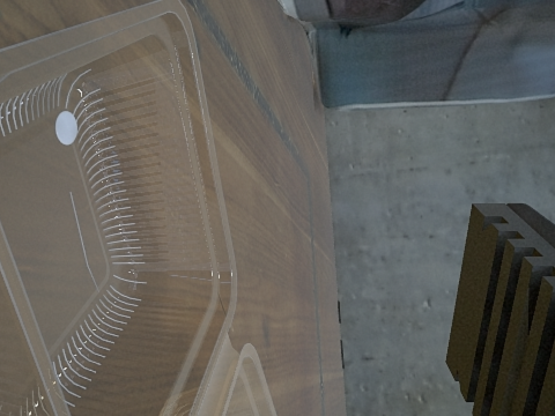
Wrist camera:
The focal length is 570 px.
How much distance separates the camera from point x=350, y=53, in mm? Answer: 894
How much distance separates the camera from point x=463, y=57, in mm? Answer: 853
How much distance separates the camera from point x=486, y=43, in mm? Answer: 855
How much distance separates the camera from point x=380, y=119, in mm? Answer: 1014
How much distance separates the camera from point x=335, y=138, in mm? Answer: 1023
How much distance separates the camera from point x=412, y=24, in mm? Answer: 839
